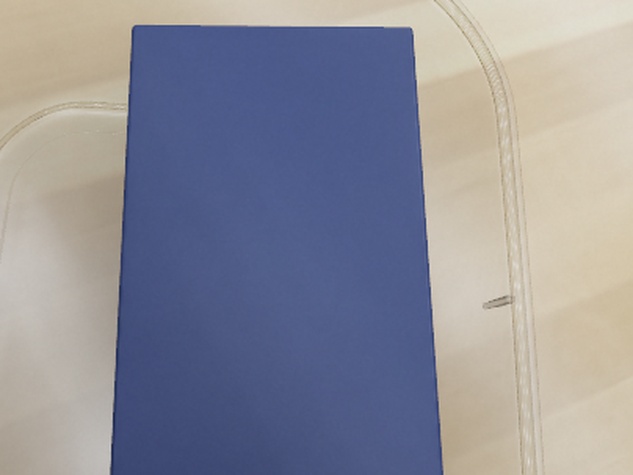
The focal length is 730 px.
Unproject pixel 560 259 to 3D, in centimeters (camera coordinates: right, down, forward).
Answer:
(7.2, 0.7, 22.4)

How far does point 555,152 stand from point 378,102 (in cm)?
11.5

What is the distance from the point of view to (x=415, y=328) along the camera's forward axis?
0.409 ft

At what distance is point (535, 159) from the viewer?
233 mm

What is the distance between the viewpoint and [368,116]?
13.8 centimetres

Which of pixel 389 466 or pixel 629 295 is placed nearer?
pixel 389 466

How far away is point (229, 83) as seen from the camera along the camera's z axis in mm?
138

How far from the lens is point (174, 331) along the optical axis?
121 millimetres

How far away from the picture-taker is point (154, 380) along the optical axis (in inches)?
4.62

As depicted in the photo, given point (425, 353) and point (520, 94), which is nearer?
point (425, 353)

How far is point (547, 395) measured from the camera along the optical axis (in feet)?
0.685

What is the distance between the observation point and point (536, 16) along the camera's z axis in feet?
0.825

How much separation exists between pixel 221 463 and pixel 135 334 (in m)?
0.026

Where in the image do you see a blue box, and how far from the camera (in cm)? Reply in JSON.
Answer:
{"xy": [268, 235], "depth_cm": 12.8}

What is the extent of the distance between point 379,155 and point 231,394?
51mm

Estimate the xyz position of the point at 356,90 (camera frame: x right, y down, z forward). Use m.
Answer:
(0.007, -0.027, 0.140)

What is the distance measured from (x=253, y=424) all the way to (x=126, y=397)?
2.1cm
